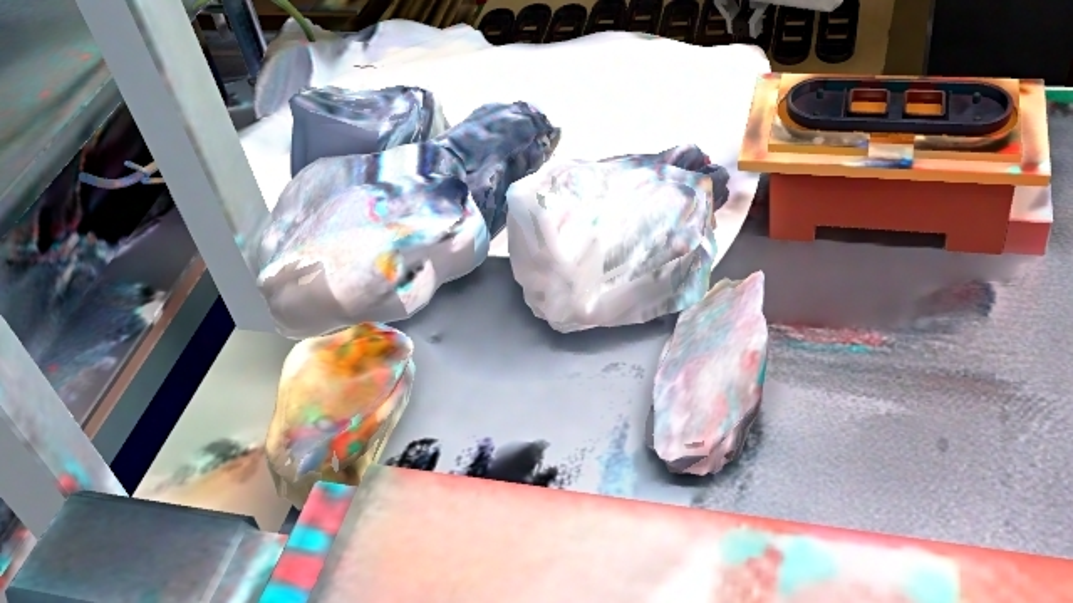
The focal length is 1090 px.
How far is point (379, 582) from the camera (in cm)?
45.9
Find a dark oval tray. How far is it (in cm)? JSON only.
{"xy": [780, 46], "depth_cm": 138.2}
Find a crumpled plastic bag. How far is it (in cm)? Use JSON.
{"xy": [349, 238], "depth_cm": 68.9}
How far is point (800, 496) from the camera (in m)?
0.61
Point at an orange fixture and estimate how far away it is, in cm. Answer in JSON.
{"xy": [822, 166], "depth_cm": 69.5}
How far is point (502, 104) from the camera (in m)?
0.85
